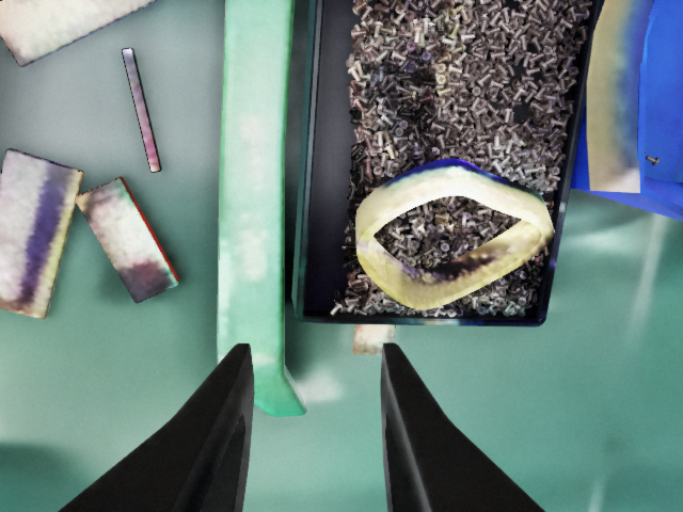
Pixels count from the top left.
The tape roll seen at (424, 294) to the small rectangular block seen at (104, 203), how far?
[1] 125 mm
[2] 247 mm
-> 1
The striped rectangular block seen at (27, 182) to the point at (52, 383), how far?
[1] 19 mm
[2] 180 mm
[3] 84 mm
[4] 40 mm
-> 3
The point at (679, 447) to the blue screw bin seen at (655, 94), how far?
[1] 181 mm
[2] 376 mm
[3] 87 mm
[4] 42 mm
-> 1
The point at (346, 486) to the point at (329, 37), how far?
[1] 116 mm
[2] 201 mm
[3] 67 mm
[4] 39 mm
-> 2
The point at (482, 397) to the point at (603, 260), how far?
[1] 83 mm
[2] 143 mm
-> 1
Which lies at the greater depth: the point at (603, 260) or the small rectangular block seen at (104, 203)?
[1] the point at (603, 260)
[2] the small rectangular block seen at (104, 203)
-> 1
